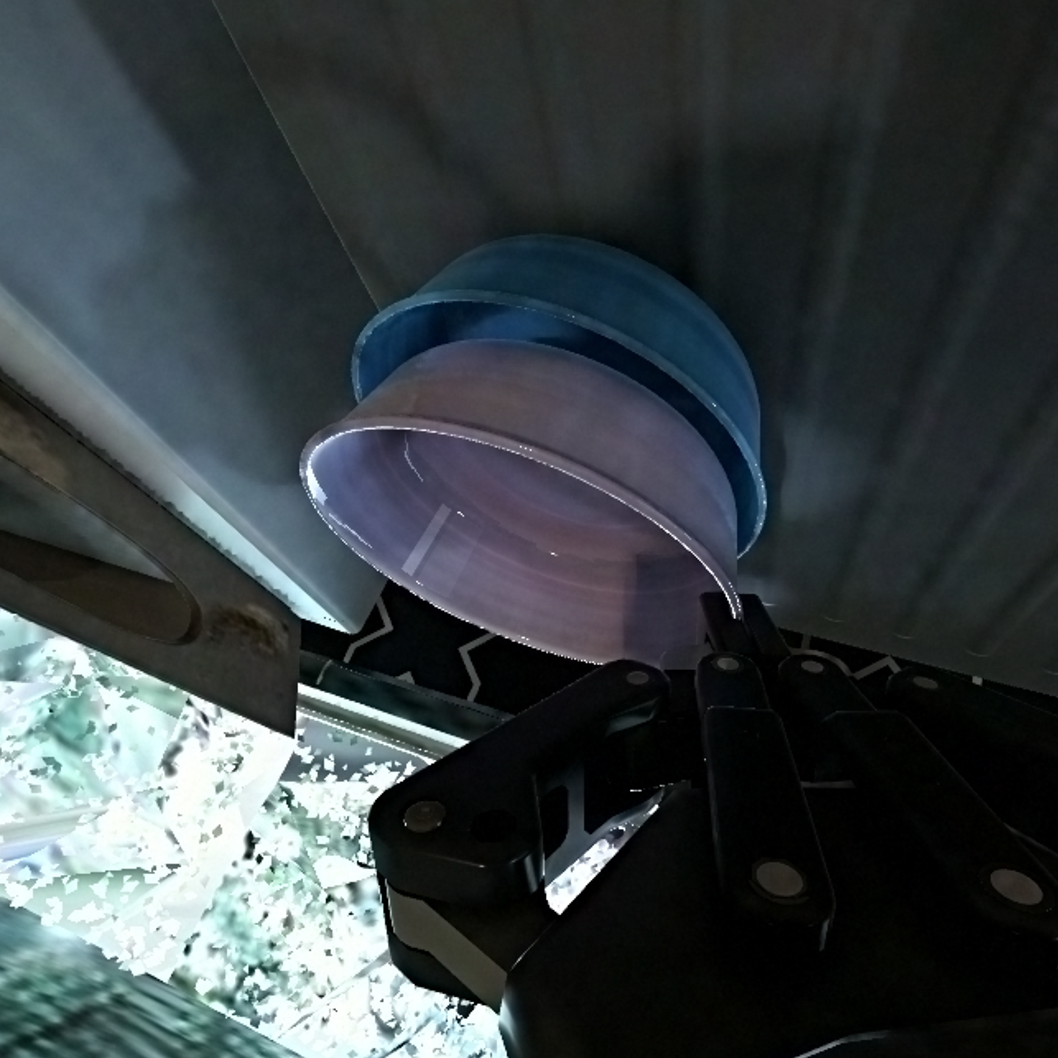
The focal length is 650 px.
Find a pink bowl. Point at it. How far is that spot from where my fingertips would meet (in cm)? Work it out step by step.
Where the fingertips would meet: at (724, 628), depth ≈ 17.1 cm
Pink bowl: at (466, 464), depth ≈ 20.3 cm
Forward = object depth − fingertip depth = 20.3 − 17.1 = 3.2 cm
Right of the fingertips ≈ -7.3 cm
Down from the fingertips ≈ -4.9 cm
Straight-line distance = √(forward² + right² + down²) = √(3.2² + (-7.3)² + (-4.9)²) = 9.4 cm
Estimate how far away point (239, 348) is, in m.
0.269
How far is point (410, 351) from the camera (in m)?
0.187
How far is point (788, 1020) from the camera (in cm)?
6.3
